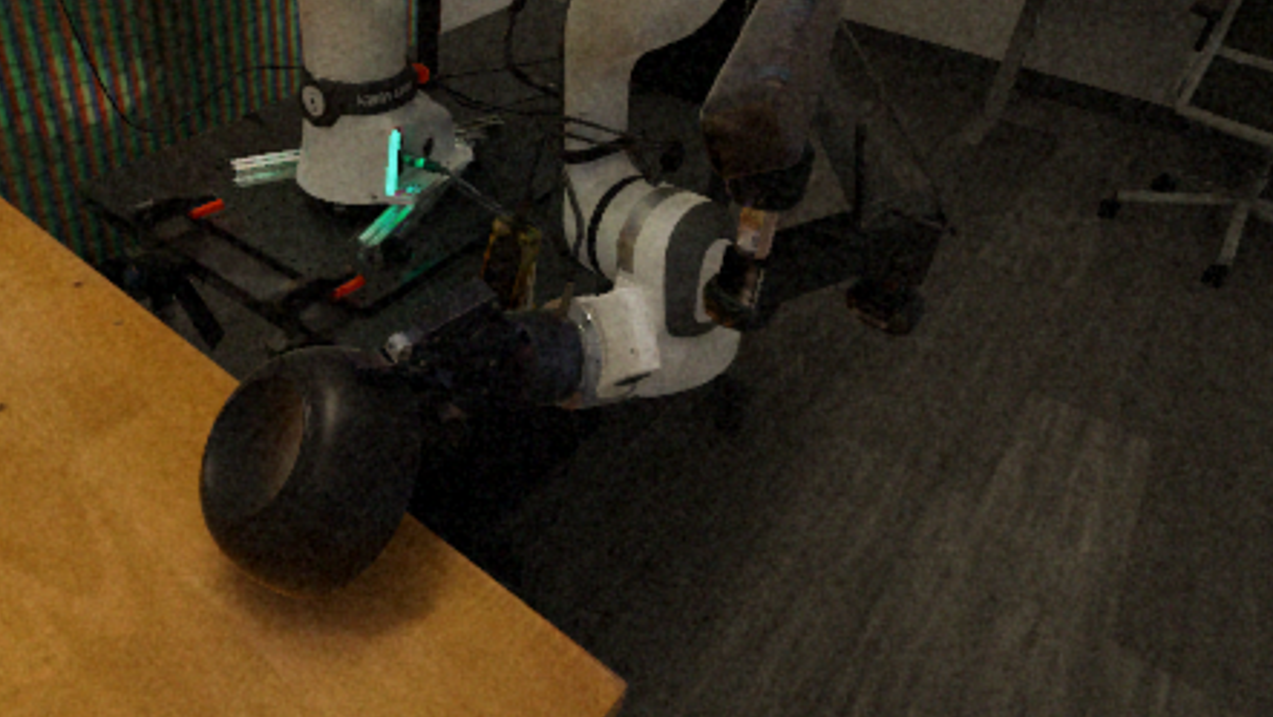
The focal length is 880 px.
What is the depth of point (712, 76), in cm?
138.4
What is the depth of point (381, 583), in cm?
61.5
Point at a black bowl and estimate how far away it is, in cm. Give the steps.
Location: (277, 505)
Endpoints: (253, 579), (356, 374)
Apparent size = √((356 − 253)² + (579 − 374)²) = 229 px
Physical size ≈ 14.2 cm
Distance from the camera = focal length × physical size / apparent size = 880 × 14.2 / 229 = 54.6 cm
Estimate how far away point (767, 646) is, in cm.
141.2
